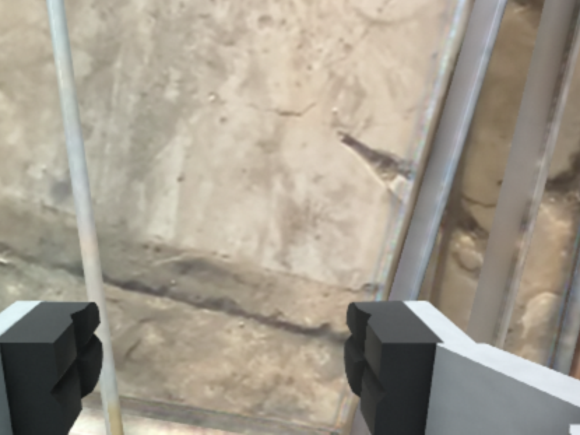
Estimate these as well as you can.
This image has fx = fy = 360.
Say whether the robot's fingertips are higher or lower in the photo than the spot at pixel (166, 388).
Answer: higher
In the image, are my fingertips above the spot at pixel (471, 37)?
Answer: no
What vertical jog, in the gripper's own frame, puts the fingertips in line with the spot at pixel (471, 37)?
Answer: 11.0 cm up
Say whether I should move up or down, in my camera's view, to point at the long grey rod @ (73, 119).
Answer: up
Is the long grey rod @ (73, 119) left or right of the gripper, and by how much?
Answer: 10.9 cm to the left
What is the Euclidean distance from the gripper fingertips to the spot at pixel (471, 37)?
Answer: 29.3 cm
